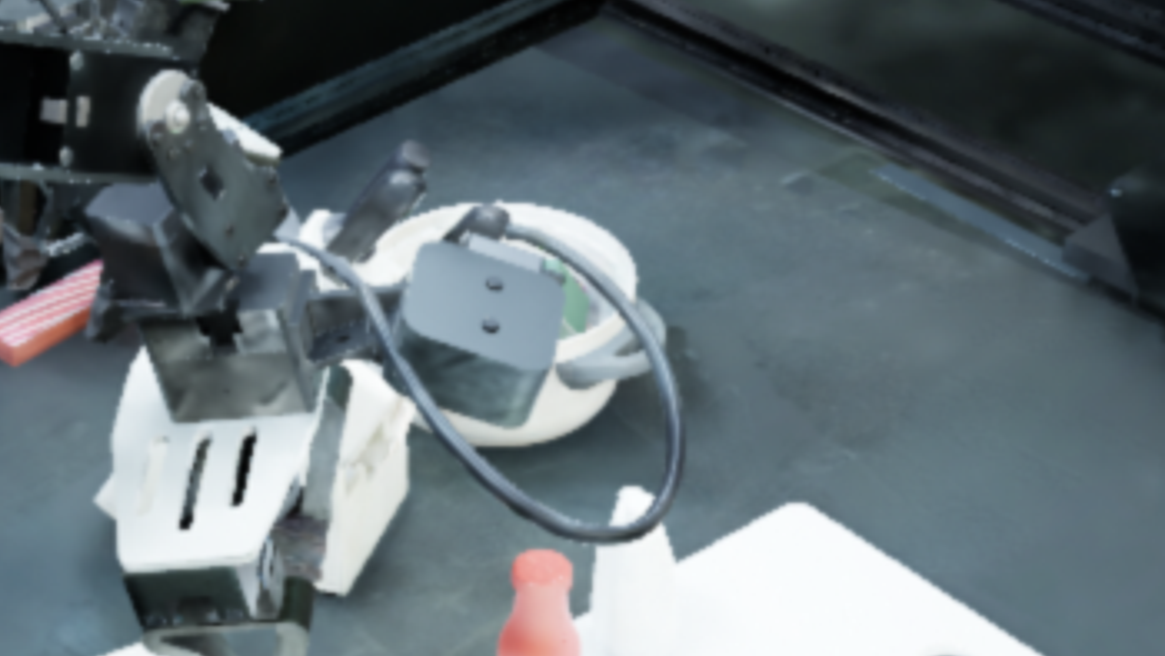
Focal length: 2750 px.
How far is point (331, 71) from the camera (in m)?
1.418
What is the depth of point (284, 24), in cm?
137.6
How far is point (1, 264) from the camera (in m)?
1.292
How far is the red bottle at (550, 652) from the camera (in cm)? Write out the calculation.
Real size ≈ 2.9 cm
Edge pixels: (499, 650), (581, 654)
Size in pixels = √((581 − 499)² + (654 − 650)²) = 82 px
Depth = focal length × real size ÷ size in pixels = 2750 × 2.9 ÷ 82 = 97.3 cm
